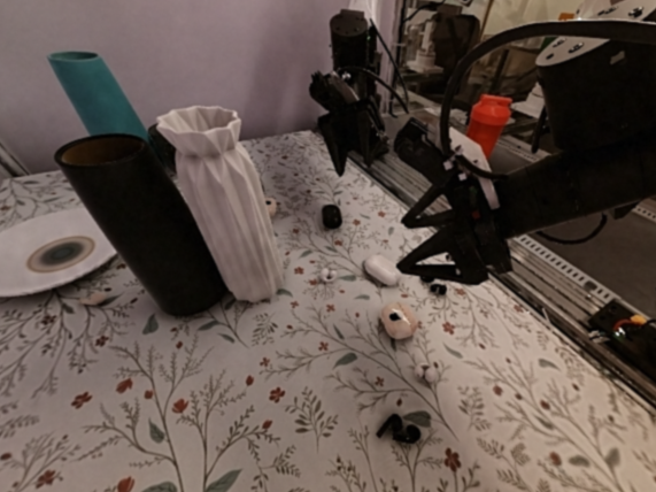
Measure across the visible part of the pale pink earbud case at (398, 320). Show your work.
Physical size ≈ 5.1 cm
Edges: (390, 304), (406, 336)
Size in the image = √((406 - 390)² + (336 - 304)²) = 36 px
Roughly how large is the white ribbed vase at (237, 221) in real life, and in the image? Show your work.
Physical size ≈ 24.1 cm
Edges: (191, 107), (268, 297)
Size in the image = √((268 - 191)² + (297 - 107)²) = 205 px
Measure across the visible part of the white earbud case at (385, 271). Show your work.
Physical size ≈ 6.5 cm
Edges: (366, 258), (399, 280)
Size in the image = √((399 - 366)² + (280 - 258)²) = 40 px
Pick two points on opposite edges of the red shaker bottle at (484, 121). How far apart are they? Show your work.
Physical size ≈ 8.7 cm
Edges: (471, 114), (501, 130)
Size in the image = √((501 - 471)² + (130 - 114)²) = 34 px
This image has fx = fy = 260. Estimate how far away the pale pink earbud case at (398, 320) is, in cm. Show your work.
Depth = focal length × physical size / size in the image = 260 × 5.1 / 36 = 36.8 cm
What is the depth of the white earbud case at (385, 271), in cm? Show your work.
Depth = focal length × physical size / size in the image = 260 × 6.5 / 40 = 42.2 cm
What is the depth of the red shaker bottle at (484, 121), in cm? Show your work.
Depth = focal length × physical size / size in the image = 260 × 8.7 / 34 = 66.5 cm
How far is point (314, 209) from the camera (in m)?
0.566
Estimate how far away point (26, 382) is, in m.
0.304
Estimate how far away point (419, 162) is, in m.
0.205
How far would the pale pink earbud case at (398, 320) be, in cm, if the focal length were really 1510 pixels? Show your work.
Depth = focal length × physical size / size in the image = 1510 × 5.1 / 36 = 213.9 cm
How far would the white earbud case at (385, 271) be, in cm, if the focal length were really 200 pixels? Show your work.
Depth = focal length × physical size / size in the image = 200 × 6.5 / 40 = 32.5 cm
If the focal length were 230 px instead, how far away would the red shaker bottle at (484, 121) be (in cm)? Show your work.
Depth = focal length × physical size / size in the image = 230 × 8.7 / 34 = 58.9 cm
